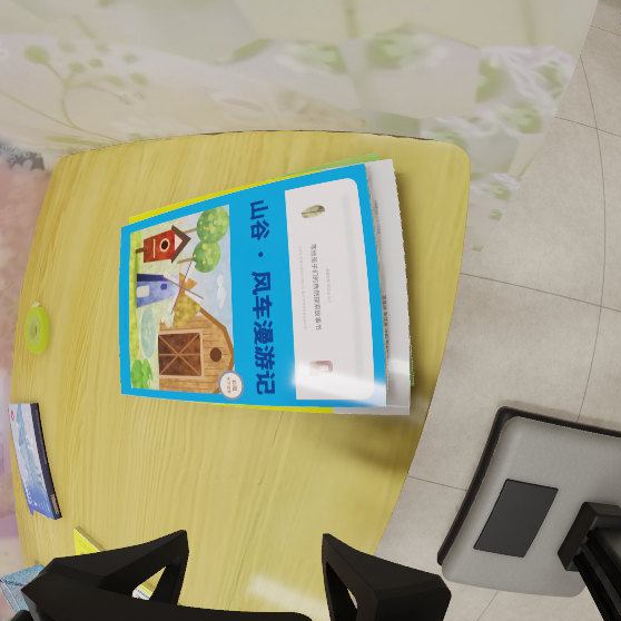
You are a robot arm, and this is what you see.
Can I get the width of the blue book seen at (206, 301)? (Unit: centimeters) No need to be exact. 15
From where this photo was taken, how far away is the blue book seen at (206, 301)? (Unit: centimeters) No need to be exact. 25
